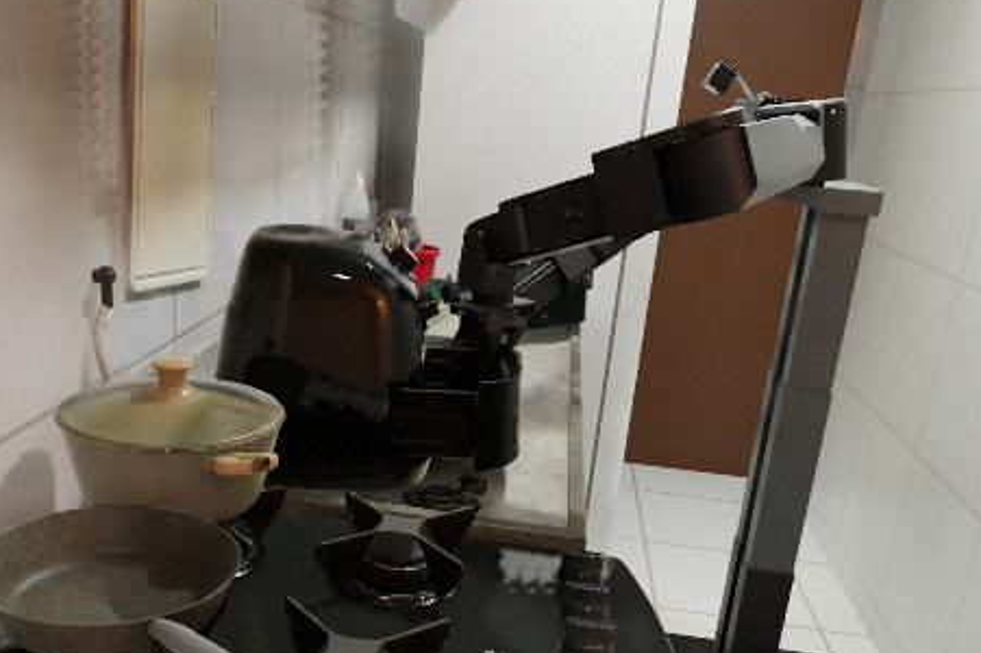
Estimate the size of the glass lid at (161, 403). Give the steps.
Real size ~ 21.1 cm
Endpoints: (60, 403), (280, 403)
Size in the image = 280 - 60 = 220 px
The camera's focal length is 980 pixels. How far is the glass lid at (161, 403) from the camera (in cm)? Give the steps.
Depth = focal length * real size / size in the image = 980 * 21.1 / 220 = 94.0 cm
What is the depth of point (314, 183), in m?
1.928
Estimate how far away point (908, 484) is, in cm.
257.3
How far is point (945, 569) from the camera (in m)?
2.286
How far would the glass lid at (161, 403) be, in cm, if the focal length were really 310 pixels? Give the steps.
Depth = focal length * real size / size in the image = 310 * 21.1 / 220 = 29.7 cm
